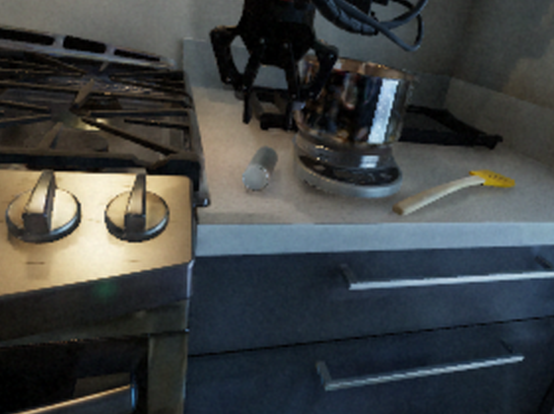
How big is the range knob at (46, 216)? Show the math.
Physical span ~ 5.1 cm
Edges: (23, 193), (66, 236)
Span in pixels = sqrt((66 - 23)**2 + (236 - 193)**2) = 61 px
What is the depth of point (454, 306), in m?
0.629
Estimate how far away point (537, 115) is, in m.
0.887
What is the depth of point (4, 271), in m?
0.305
